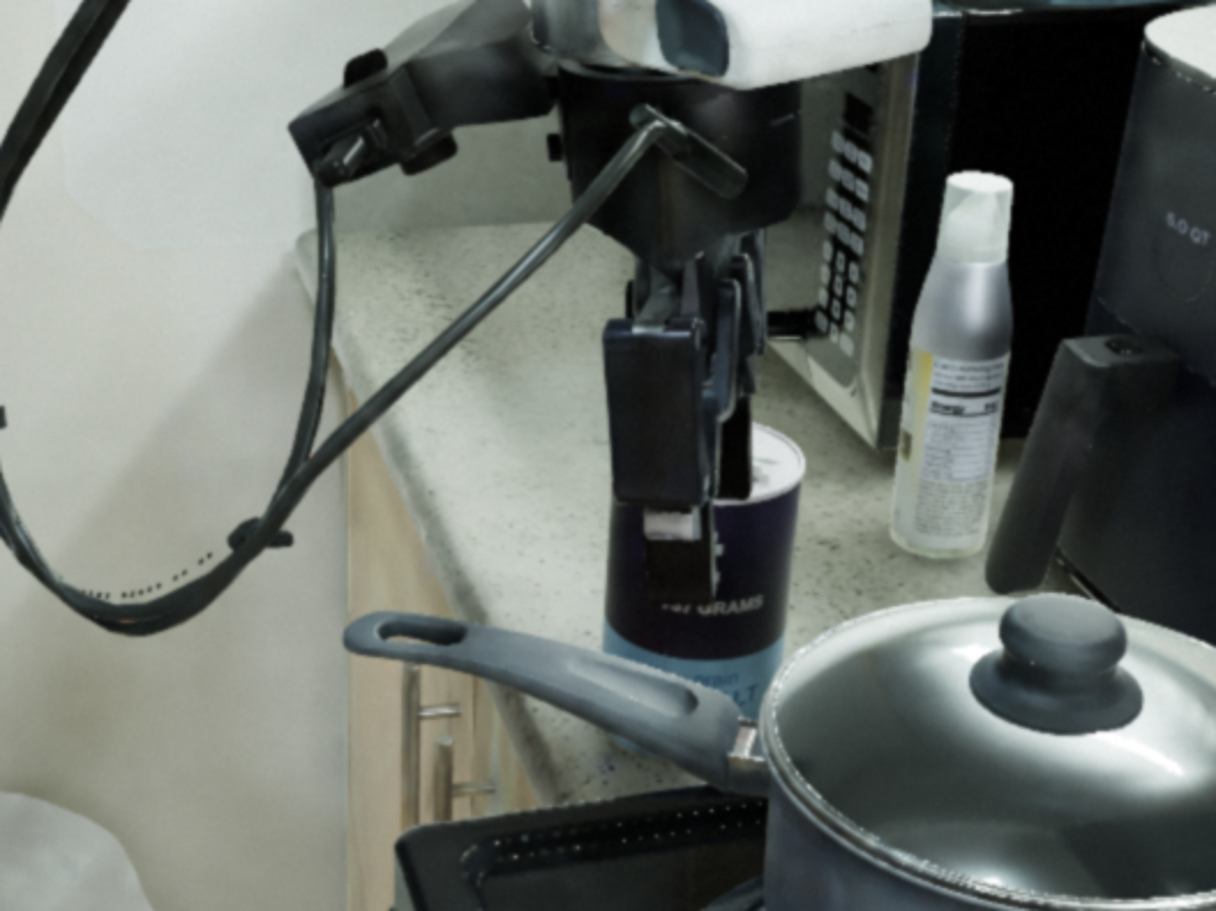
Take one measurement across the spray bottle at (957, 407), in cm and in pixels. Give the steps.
Physical size ≈ 5.1 cm
Edge pixels: (904, 401), (1001, 413)
Apparent size = √((1001 - 904)² + (413 - 401)²) = 98 px
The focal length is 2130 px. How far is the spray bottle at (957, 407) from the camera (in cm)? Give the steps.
Distance = focal length · physical size / apparent size = 2130 · 5.1 / 98 = 110.8 cm
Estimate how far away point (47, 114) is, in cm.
58.3
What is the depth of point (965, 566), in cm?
115.8
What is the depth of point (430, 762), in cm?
145.1
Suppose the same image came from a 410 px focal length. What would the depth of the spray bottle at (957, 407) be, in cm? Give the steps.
Distance = focal length · physical size / apparent size = 410 · 5.1 / 98 = 21.3 cm
